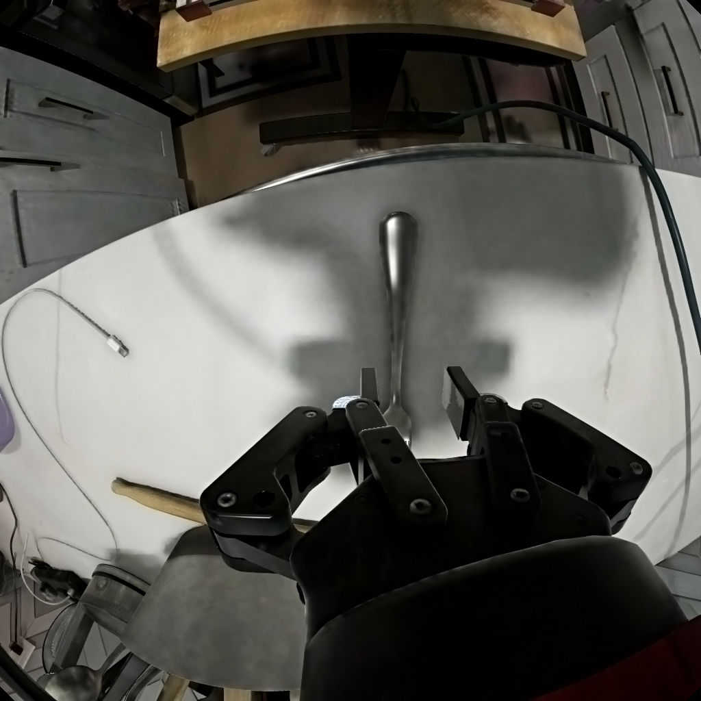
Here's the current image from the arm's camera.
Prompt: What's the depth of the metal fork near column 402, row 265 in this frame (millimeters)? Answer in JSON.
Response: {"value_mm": 189}

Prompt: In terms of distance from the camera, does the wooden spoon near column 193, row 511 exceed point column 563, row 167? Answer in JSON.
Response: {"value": true}

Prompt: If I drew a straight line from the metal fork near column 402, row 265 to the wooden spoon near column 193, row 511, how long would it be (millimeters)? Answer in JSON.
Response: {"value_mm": 263}

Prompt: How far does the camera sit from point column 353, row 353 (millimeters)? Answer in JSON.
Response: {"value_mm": 213}

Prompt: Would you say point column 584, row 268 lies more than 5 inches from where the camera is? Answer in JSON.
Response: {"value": true}

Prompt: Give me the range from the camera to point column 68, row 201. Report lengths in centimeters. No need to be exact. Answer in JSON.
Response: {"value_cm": 42}

